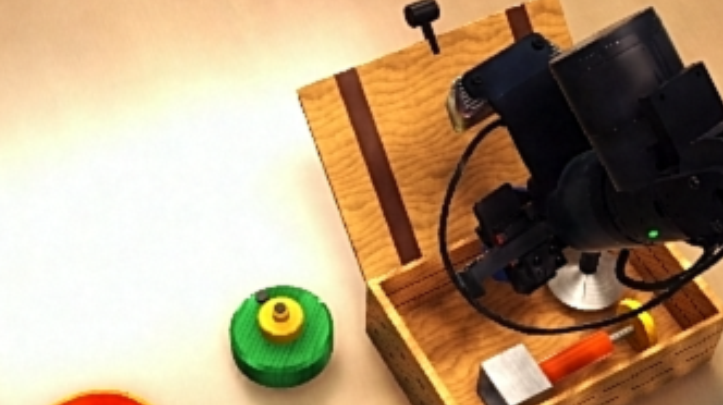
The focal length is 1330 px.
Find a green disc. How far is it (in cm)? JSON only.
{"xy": [297, 327], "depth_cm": 88.2}
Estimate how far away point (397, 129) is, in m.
0.89
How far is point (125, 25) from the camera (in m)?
1.09
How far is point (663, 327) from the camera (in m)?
0.94
